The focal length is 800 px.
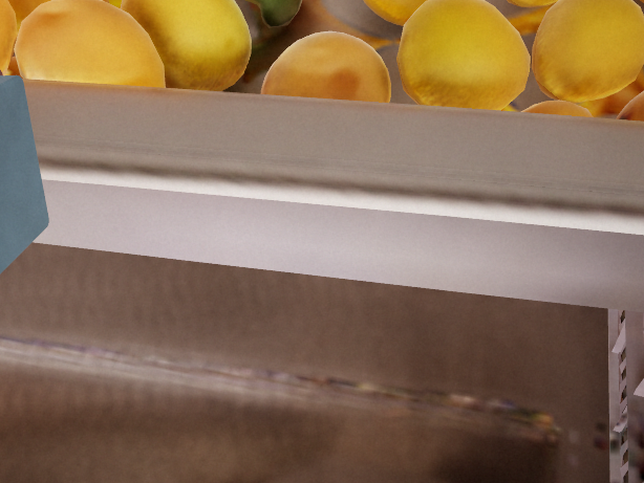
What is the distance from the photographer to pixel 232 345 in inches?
26.19

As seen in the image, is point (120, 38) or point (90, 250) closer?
point (120, 38)

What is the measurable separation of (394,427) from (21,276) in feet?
1.170

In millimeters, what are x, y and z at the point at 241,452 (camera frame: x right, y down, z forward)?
(-62, 163, 619)

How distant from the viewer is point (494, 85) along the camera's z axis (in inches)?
9.20

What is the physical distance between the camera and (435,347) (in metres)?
0.651

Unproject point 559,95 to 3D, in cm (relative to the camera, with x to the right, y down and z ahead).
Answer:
(7.3, -4.5, 24.6)

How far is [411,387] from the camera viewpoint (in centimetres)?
63.5

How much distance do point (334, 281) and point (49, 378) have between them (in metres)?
0.250

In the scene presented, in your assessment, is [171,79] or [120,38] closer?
[120,38]

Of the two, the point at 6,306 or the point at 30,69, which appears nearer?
the point at 30,69

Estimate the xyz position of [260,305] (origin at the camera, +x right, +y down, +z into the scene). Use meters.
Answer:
(-0.052, 0.054, 0.682)

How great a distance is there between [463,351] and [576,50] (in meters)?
0.439

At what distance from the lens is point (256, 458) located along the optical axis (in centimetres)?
61.5

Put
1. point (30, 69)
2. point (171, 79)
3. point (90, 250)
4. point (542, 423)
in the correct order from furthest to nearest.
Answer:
point (90, 250) → point (542, 423) → point (171, 79) → point (30, 69)

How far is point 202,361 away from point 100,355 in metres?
0.088

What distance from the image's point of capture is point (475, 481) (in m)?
0.595

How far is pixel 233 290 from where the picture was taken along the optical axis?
2.268ft

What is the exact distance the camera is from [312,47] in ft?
0.786

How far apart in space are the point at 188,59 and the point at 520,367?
46.0 centimetres

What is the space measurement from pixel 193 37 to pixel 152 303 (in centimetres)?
46.7

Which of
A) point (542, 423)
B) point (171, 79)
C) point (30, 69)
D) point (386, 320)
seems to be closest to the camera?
point (30, 69)

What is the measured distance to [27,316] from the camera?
0.693 m
